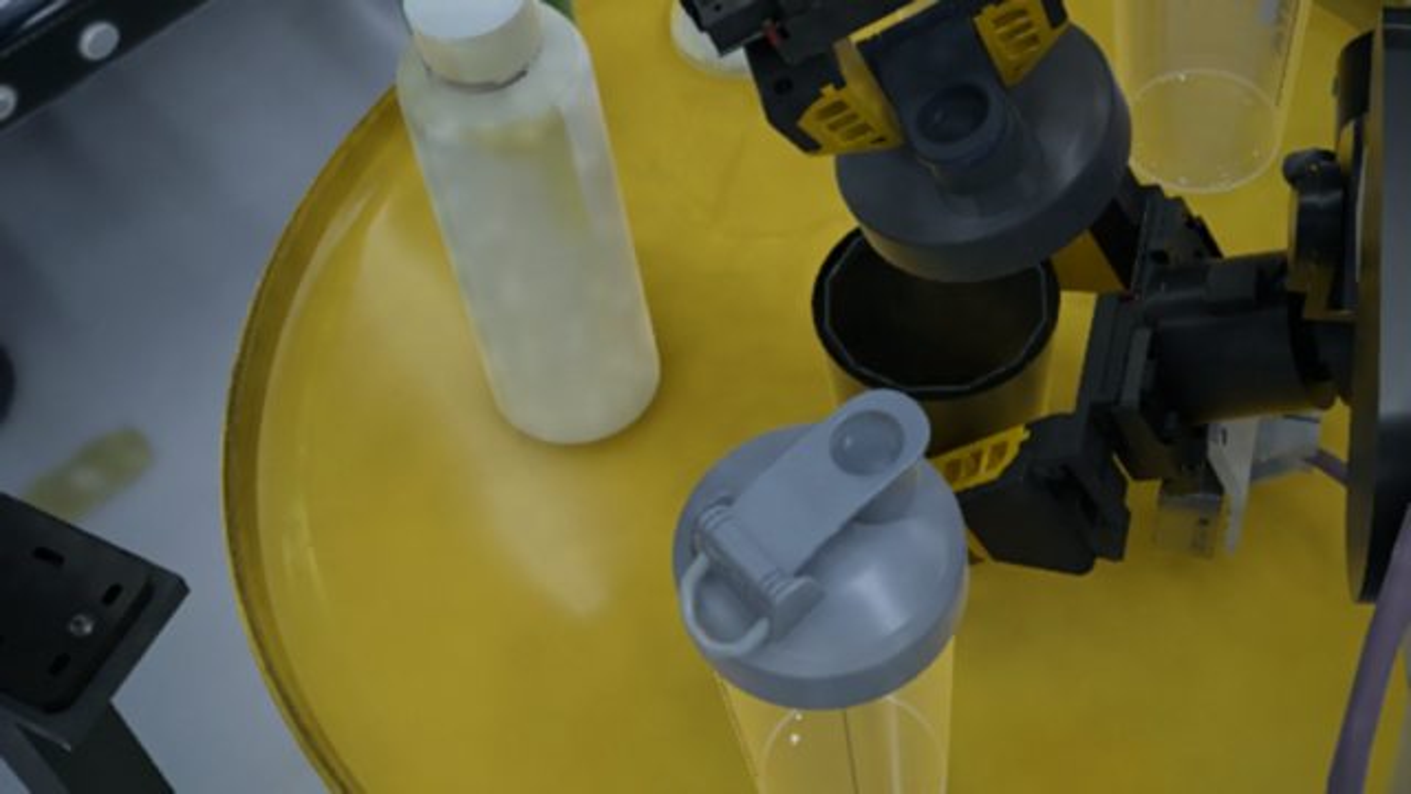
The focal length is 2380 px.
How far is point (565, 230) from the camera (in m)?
0.877
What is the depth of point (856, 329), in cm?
90.6
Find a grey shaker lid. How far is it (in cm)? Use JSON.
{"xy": [770, 594], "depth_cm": 71.1}
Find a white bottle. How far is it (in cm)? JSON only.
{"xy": [552, 248], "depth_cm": 88.1}
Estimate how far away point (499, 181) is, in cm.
84.7
